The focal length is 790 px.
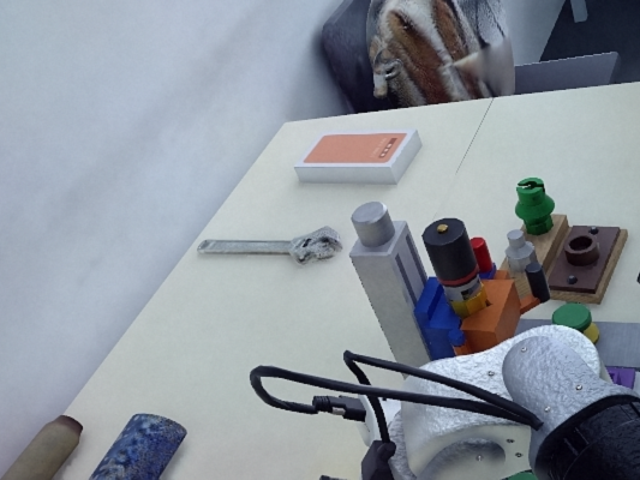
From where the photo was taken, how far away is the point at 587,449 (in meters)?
0.348

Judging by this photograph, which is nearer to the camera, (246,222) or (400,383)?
(400,383)

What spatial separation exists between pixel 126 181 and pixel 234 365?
340 millimetres

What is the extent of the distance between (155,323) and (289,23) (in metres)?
0.690

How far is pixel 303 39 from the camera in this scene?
1.544 metres

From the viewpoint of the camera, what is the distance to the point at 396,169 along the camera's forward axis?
45.34 inches

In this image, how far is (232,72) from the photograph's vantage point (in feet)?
4.433

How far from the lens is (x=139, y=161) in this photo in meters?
1.158

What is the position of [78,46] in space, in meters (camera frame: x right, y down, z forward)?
(-0.327, -0.262, 1.064)

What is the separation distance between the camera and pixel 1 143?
3.143 ft

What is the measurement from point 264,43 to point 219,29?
0.131 meters

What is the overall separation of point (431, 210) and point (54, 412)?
56.2 centimetres

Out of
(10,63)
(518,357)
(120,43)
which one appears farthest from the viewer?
(120,43)

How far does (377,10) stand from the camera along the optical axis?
5.060ft

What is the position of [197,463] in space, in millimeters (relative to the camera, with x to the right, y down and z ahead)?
(-133, 243, 856)

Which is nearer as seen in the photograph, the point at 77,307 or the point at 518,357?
the point at 518,357

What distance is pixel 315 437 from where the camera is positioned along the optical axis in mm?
825
